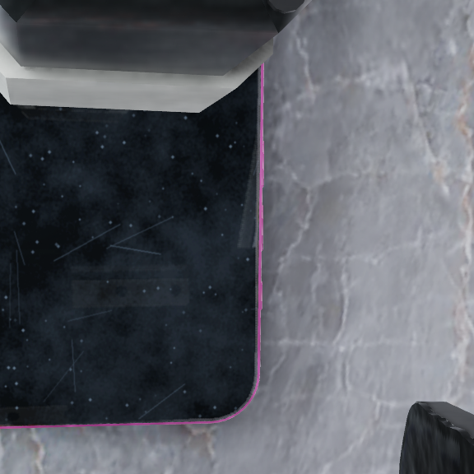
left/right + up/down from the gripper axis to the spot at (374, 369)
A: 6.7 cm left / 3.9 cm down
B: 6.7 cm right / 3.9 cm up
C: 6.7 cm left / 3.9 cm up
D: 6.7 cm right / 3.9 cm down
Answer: D
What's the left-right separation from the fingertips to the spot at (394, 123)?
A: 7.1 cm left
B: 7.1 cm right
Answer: B
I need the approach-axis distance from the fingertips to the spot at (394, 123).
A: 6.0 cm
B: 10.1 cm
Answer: B
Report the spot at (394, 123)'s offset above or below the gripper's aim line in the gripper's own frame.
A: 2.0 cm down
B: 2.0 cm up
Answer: B
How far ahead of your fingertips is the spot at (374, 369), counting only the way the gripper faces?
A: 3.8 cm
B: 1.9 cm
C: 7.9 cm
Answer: C
